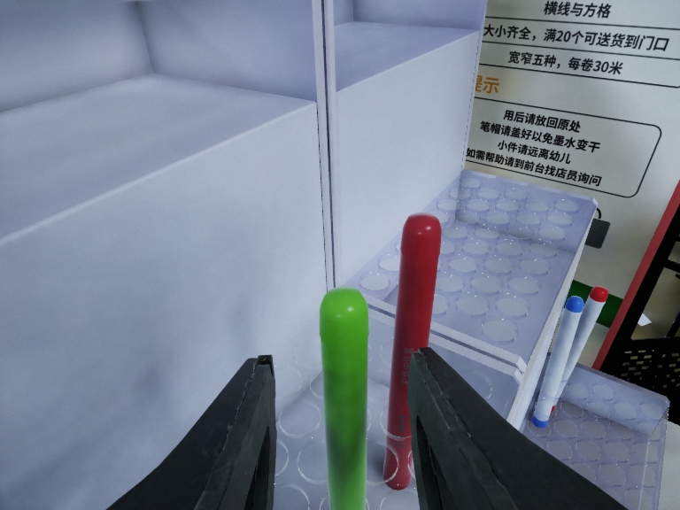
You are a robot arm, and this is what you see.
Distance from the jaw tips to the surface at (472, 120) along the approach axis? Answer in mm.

295

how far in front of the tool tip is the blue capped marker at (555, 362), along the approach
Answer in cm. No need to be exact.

13

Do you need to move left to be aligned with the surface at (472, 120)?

no

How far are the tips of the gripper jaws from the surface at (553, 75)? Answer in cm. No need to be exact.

30

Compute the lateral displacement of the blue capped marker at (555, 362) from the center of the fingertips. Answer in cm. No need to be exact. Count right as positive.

14

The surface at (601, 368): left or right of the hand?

right

